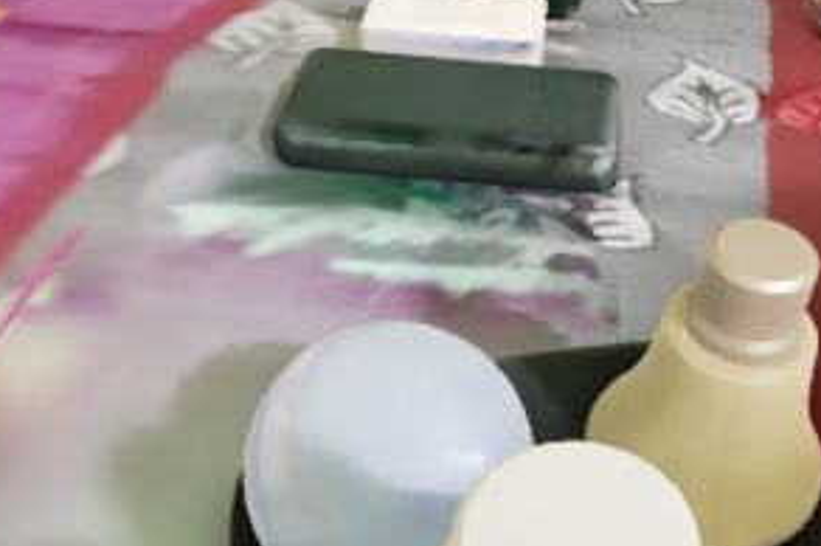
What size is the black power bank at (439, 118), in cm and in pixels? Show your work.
True span ≈ 12.5 cm
Edge pixels: (281, 105), (620, 134)
Span in the image = sqrt((620 - 281)^2 + (134 - 105)^2) = 340 px
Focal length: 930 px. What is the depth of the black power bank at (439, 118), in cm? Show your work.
Depth = focal length * true span / span in the image = 930 * 12.5 / 340 = 34.2 cm
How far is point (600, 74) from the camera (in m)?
0.368
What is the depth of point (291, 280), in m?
0.295
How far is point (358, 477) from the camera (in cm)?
16.5
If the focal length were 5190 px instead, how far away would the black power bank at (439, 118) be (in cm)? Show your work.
Depth = focal length * true span / span in the image = 5190 * 12.5 / 340 = 190.8 cm
